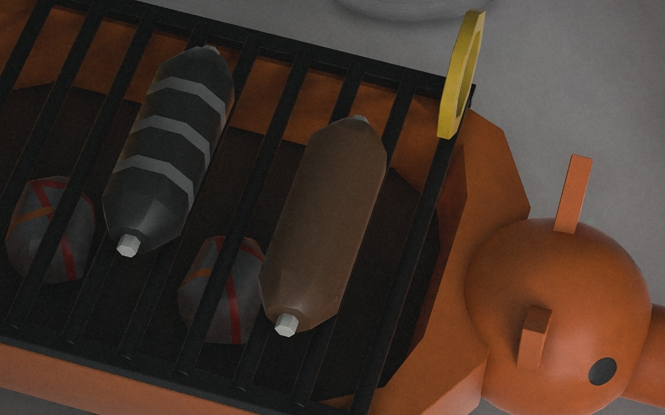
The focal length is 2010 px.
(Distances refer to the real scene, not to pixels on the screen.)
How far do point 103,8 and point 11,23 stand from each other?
0.100 feet

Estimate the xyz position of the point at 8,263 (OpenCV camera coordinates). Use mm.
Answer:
(-95, 16, 589)

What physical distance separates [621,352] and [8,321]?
0.165 m

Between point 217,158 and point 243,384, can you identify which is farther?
point 217,158

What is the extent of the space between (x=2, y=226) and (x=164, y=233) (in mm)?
48

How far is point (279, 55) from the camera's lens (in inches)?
23.32

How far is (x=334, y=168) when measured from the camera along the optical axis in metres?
0.543

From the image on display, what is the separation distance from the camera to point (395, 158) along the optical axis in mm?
607

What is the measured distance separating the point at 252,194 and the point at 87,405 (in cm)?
7.4

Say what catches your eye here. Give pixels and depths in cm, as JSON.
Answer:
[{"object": "striped sausage", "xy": [196, 117], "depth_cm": 55.3}, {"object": "brown sausage", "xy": [319, 215], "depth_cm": 53.4}]

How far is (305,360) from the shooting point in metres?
0.533

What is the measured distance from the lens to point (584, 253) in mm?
544

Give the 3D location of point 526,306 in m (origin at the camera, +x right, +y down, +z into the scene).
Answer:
(0.052, 0.027, 0.537)

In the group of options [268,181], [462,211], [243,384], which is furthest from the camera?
[268,181]

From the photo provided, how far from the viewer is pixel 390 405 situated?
1.746ft

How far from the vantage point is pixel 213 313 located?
21.30 inches

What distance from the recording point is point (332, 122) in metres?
0.575

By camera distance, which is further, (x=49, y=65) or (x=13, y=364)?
(x=49, y=65)
